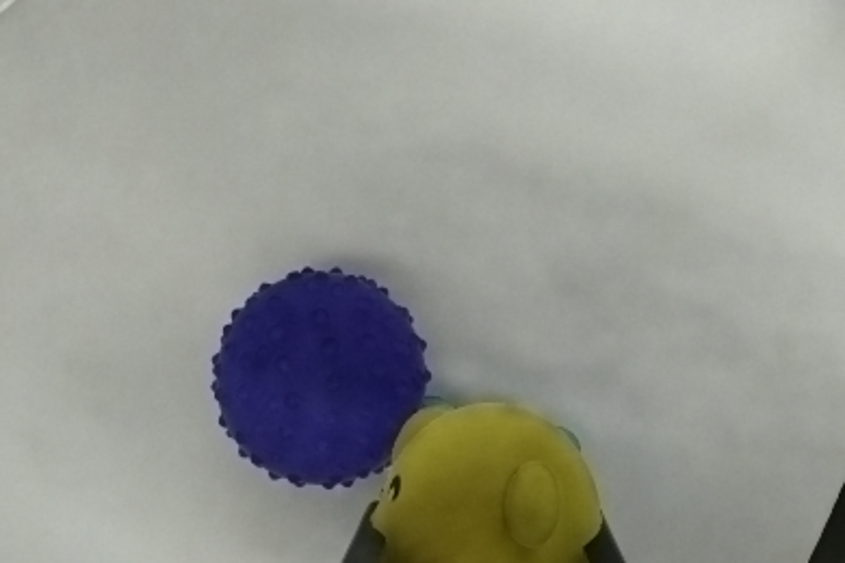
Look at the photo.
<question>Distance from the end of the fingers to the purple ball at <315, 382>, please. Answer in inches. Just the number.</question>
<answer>4.0</answer>
